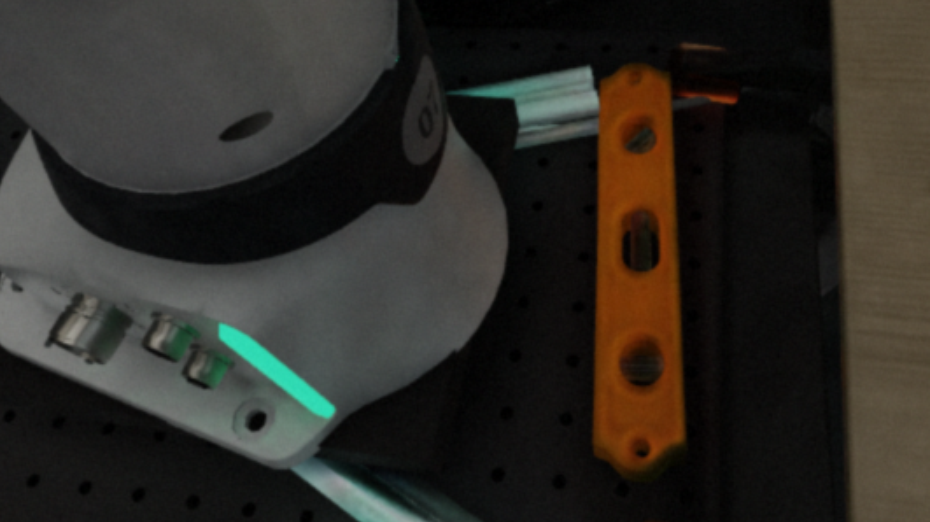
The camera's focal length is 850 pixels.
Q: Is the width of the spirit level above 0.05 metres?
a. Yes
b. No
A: b
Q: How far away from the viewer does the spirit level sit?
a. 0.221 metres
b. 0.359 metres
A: b
